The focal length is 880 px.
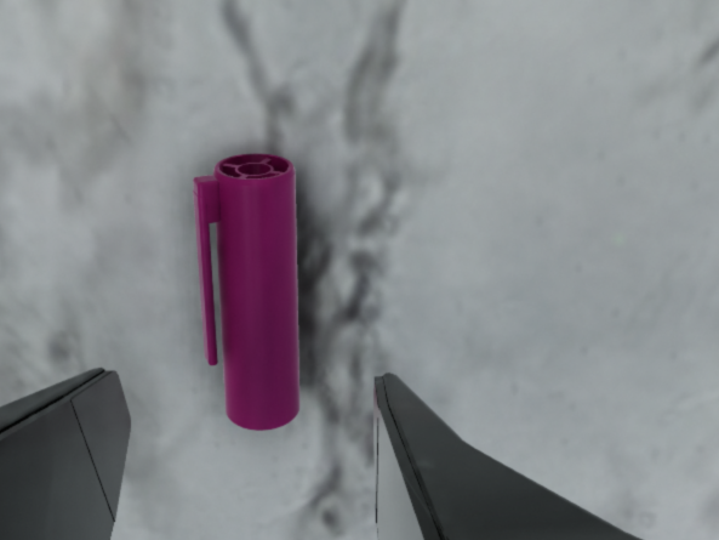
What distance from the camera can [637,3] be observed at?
128mm

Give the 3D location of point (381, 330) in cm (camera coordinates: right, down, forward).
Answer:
(0.4, 1.1, 15.3)

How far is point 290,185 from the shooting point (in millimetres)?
131

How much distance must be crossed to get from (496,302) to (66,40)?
81 mm

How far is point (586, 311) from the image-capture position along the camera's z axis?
0.15 metres

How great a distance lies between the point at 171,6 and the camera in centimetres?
12.9

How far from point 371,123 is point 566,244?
39 millimetres

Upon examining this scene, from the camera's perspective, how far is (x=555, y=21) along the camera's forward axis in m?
0.13

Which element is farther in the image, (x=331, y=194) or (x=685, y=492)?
(x=685, y=492)

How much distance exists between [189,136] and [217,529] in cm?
8.1

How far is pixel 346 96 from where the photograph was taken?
0.14 m

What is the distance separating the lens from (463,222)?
0.14 meters

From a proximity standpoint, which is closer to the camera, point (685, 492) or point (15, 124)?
point (15, 124)

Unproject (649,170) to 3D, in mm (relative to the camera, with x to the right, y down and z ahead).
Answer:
(46, -16, 140)

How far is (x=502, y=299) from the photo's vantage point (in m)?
0.15

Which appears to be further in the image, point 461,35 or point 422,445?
point 461,35

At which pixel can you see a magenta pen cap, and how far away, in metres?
[250,243], 0.131 metres

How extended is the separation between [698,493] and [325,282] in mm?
85
